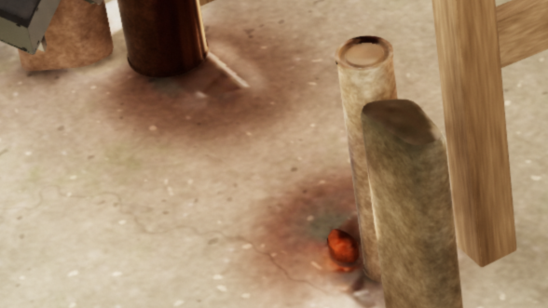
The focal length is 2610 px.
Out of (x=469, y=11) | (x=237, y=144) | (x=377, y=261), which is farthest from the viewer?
(x=237, y=144)

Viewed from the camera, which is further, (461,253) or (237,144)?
(237,144)

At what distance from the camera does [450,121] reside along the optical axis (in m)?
2.71

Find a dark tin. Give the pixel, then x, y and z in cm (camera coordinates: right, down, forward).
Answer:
(156, 25), at (-14.0, -15.2, 309.6)

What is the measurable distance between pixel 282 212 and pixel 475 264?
9.44 inches

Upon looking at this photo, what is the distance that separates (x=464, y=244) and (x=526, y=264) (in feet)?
0.23

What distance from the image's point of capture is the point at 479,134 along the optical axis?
2693 millimetres

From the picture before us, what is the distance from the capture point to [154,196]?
2.96 metres

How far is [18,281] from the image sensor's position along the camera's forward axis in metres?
2.87

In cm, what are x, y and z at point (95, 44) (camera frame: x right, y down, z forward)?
(-21.6, -13.3, 316.2)

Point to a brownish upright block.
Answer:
(432, 305)

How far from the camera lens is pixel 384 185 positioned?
2.62 meters

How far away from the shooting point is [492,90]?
8.763 feet

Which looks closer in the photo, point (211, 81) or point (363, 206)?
point (363, 206)

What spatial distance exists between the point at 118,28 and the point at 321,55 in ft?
0.89

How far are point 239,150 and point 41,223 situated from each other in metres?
0.24

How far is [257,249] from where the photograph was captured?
286.7cm

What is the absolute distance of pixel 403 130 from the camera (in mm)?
2555

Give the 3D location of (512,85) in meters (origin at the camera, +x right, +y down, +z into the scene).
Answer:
(0.277, -0.080, 3.045)
